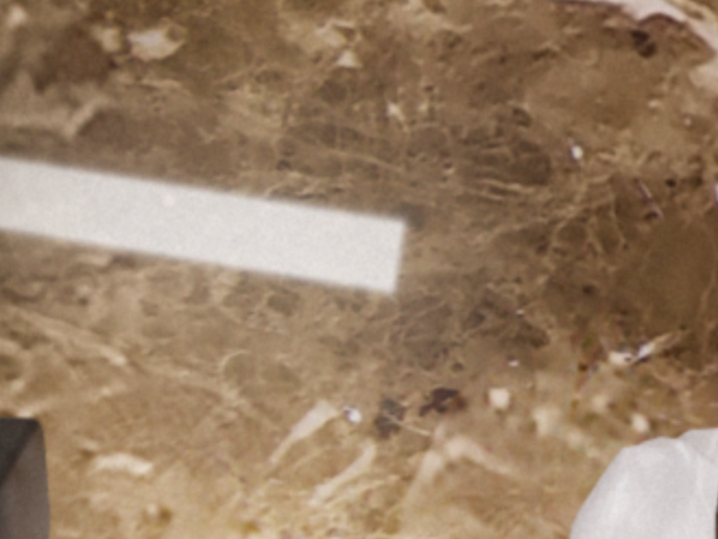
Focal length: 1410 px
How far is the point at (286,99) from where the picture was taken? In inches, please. 16.9 in.
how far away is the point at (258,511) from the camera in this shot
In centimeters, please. 38.6 cm.
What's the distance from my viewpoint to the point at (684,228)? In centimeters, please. 41.9 cm.
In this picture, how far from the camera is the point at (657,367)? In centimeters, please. 40.4 cm.
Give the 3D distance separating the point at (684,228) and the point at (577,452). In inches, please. 3.0 in.
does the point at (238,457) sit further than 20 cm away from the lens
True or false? True.
